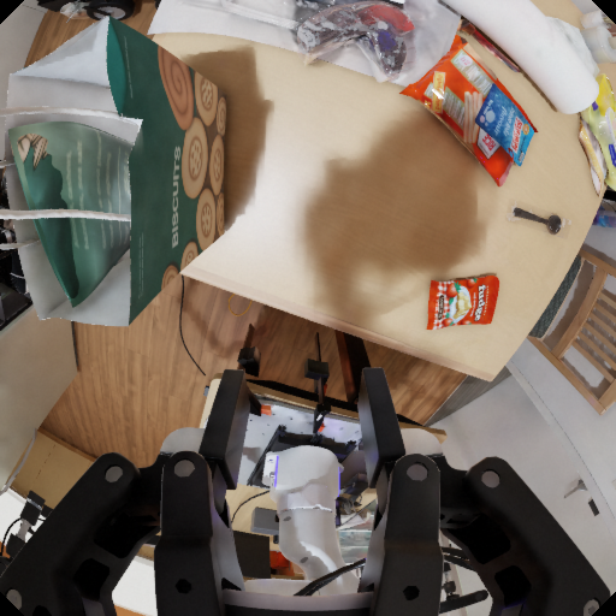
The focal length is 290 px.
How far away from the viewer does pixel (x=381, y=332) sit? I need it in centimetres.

50.8 cm.

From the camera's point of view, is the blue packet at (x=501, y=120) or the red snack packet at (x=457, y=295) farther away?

The red snack packet.

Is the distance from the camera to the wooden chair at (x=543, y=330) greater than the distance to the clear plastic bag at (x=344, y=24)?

Yes.

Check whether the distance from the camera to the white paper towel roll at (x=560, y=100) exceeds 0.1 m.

Yes.

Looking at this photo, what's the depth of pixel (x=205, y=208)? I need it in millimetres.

316 mm.

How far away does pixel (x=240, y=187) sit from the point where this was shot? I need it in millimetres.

382 mm.

